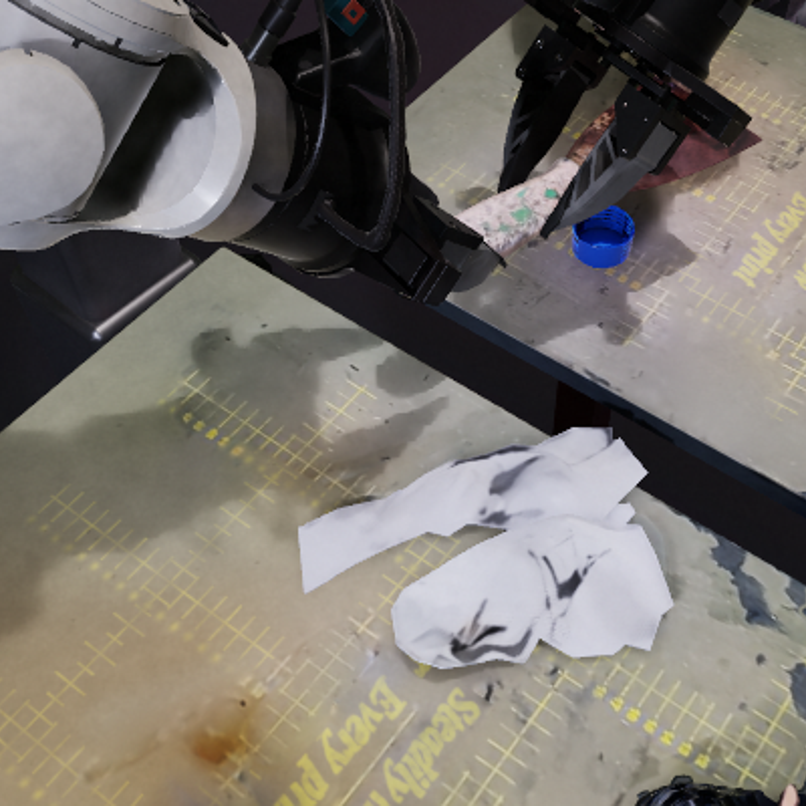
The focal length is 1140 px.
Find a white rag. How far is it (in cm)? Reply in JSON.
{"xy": [506, 583], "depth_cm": 60.1}
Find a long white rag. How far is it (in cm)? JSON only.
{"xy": [496, 484], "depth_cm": 64.5}
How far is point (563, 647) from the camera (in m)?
0.59
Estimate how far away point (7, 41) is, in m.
0.34
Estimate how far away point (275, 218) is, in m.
0.45
